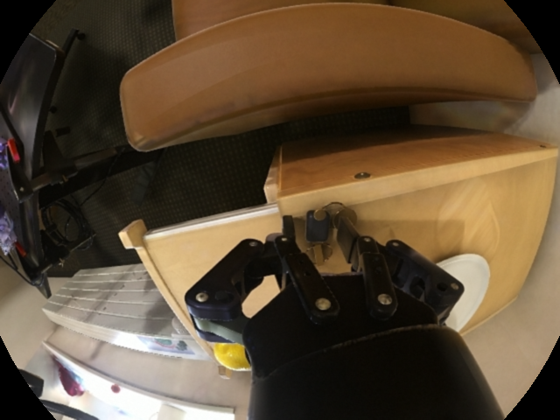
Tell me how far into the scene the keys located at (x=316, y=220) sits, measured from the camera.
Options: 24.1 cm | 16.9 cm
16.9 cm
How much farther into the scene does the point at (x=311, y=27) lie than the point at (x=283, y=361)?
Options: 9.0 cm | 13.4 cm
9.0 cm
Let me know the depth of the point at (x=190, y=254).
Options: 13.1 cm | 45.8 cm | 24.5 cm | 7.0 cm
24.5 cm
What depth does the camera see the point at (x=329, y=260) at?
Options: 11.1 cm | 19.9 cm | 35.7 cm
19.9 cm
